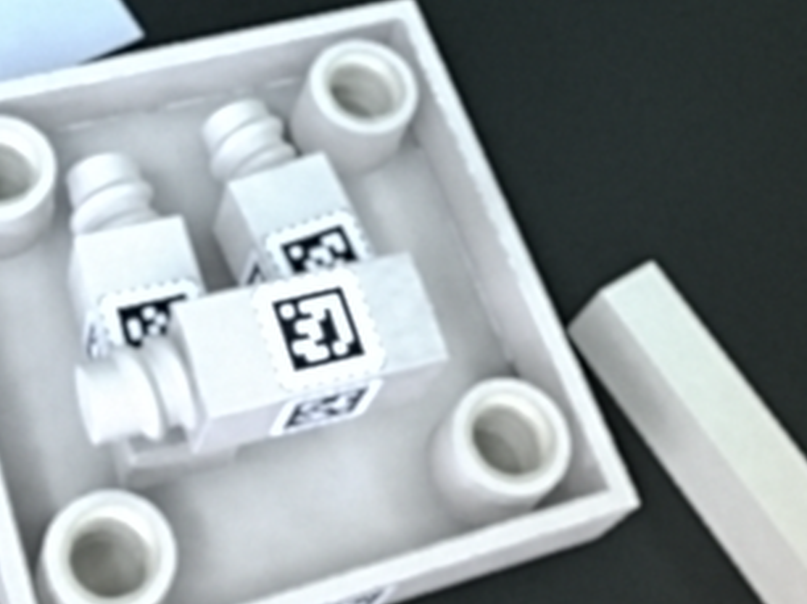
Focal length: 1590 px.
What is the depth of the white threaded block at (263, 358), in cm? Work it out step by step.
Real size ≈ 9.0 cm
Edge pixels: (79, 405), (434, 316)
Size in pixels = √((434 - 79)² + (405 - 316)²) = 366 px
Depth = focal length × real size / size in pixels = 1590 × 9.0 / 366 = 39.1 cm
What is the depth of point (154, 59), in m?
0.459
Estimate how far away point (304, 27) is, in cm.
47.2
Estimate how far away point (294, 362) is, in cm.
38.0
